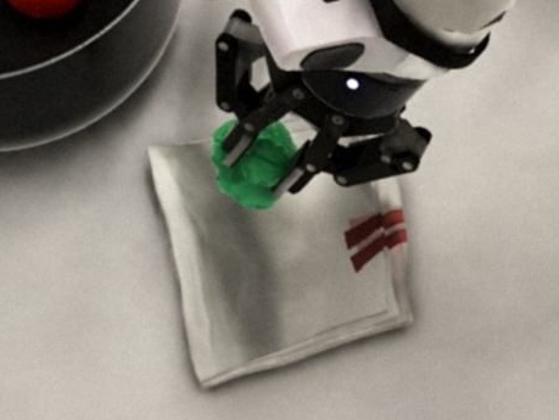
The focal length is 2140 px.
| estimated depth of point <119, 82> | 1.32 meters |
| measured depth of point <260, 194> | 1.26 meters |
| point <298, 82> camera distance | 1.15 meters |
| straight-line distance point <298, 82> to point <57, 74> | 0.19 meters |
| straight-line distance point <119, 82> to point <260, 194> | 0.13 meters |
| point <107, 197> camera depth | 1.33 meters |
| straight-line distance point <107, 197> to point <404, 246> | 0.19 meters |
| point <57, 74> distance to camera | 1.27 meters |
